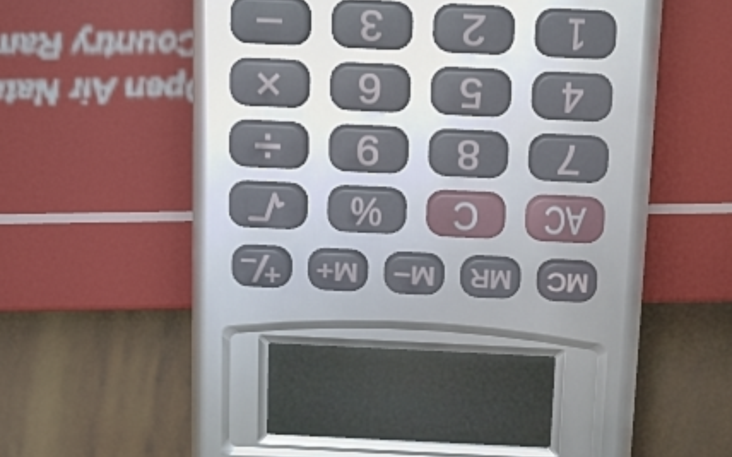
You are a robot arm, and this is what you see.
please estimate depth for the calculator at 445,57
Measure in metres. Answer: roughly 0.159 meters
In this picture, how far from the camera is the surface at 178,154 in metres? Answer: roughly 0.173 meters
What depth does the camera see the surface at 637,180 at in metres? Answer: roughly 0.160 meters
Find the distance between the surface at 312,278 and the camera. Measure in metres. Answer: roughly 0.166 meters
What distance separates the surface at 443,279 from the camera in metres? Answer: roughly 0.165 meters
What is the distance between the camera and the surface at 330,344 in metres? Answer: roughly 0.170 meters
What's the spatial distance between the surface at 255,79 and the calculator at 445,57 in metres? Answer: roughly 0.023 meters
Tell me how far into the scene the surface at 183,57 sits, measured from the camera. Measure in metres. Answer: roughly 0.170 meters
